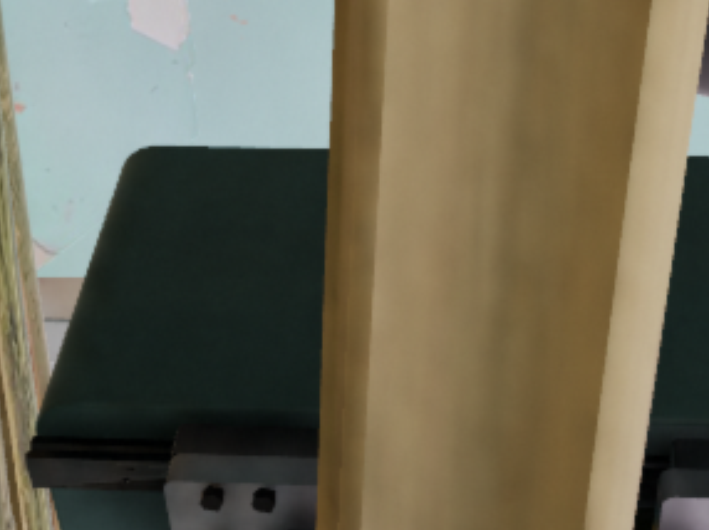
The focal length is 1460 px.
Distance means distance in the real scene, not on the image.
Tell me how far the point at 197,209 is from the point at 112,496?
0.189ft

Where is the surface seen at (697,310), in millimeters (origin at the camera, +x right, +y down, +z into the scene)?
(58, 8, 246)

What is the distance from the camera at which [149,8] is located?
1.175m

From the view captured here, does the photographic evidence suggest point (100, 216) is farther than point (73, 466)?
Yes

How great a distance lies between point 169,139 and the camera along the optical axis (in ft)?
3.987

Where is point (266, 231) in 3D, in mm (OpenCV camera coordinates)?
(-16, -6, 269)

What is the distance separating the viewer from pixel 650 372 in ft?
0.402

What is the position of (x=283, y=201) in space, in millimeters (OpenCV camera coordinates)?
(-13, -12, 276)

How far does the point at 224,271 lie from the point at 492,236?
0.144 m

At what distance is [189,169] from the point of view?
28.6 cm

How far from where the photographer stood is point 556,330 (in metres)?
0.121

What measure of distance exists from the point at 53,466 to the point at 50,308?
1072 mm

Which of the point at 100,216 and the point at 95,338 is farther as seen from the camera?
the point at 100,216

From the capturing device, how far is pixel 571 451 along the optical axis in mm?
123

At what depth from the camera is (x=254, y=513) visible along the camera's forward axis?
0.228m

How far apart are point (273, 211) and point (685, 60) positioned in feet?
0.552

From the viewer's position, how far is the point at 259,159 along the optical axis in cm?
28.7

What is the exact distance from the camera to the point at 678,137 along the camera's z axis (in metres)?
0.113
